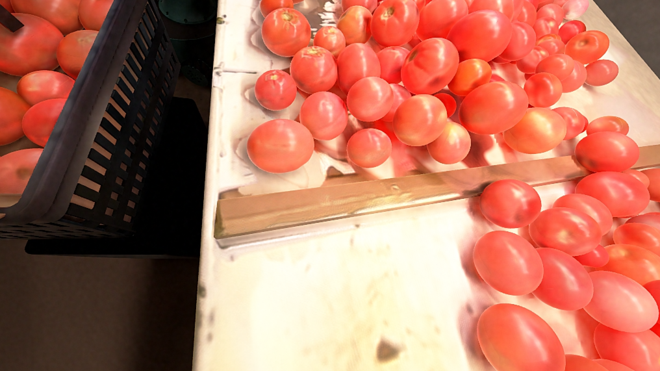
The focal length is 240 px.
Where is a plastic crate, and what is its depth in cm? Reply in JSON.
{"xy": [69, 164], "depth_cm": 31.0}
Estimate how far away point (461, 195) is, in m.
0.392
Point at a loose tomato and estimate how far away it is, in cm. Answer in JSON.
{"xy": [291, 149], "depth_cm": 30.8}
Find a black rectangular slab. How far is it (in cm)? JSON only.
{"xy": [174, 160], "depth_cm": 55.3}
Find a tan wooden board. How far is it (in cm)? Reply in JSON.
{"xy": [306, 212], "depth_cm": 32.3}
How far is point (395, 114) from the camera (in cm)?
37.1
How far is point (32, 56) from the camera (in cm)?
37.1
